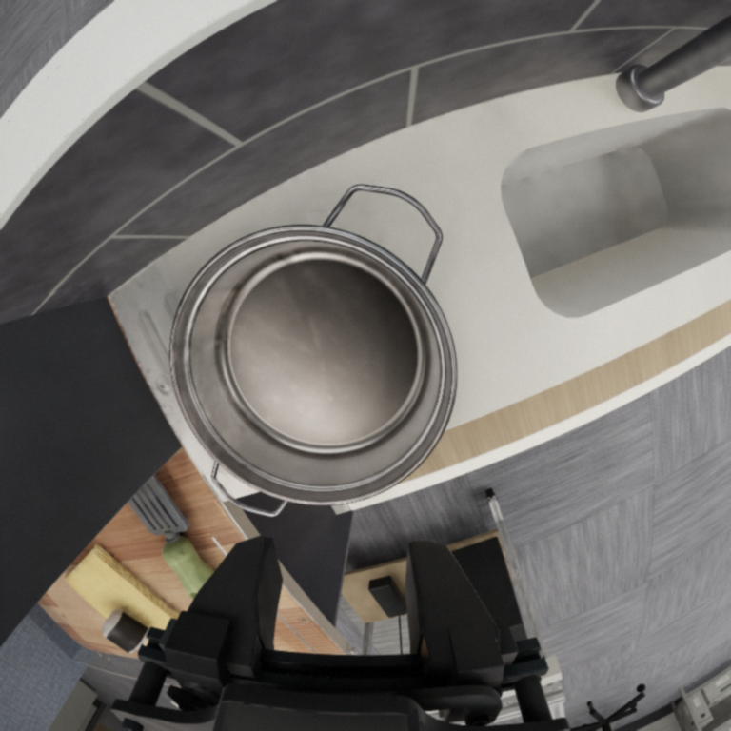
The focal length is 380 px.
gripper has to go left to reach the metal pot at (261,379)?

Yep.

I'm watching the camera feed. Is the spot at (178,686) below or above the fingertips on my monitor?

In the picture, the spot at (178,686) is below the fingertips.

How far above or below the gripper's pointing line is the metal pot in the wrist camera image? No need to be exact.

Up 4 centimetres.

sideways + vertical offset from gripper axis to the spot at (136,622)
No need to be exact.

Left 17 centimetres; down 16 centimetres.

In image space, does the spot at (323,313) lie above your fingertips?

Yep.

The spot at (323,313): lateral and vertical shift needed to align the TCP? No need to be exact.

Left 1 centimetre; up 7 centimetres.

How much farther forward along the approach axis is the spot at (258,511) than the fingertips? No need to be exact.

4 centimetres.

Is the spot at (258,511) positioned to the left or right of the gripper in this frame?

Left.

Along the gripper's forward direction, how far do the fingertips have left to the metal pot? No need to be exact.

6 centimetres.

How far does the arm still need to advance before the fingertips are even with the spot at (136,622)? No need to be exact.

6 centimetres.

